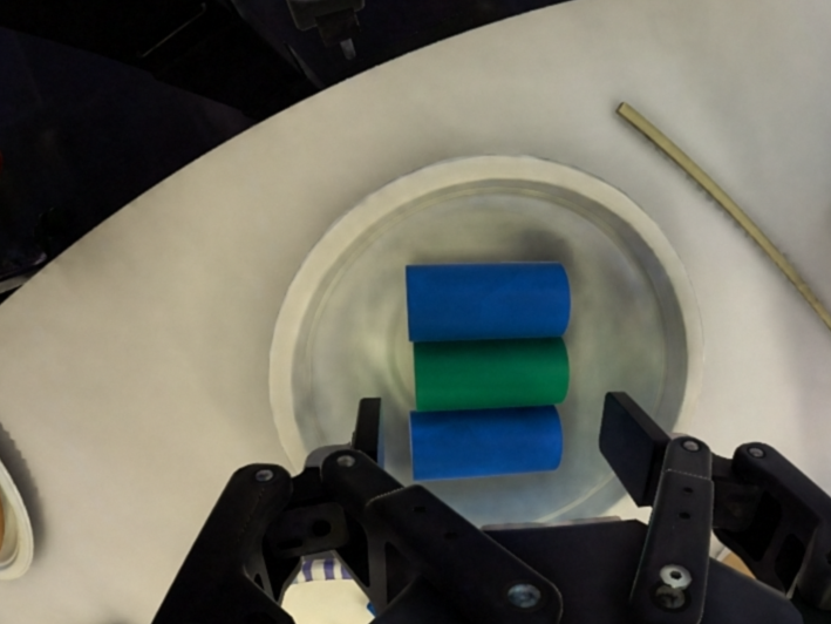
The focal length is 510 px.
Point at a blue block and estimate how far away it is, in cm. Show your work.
Pixel: (524, 310)
Edge pixels: (406, 303), (570, 297)
Size in the image = sqrt((570 - 406)^2 + (303 - 297)^2) = 164 px
Physical size ≈ 6.0 cm
Distance from the camera = focal length * physical size / size in the image = 510 * 6.0 / 164 = 18.7 cm
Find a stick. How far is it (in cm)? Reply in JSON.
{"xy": [731, 209], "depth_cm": 19.3}
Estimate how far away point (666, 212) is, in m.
0.199
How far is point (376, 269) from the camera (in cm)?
19.2
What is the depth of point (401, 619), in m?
0.073
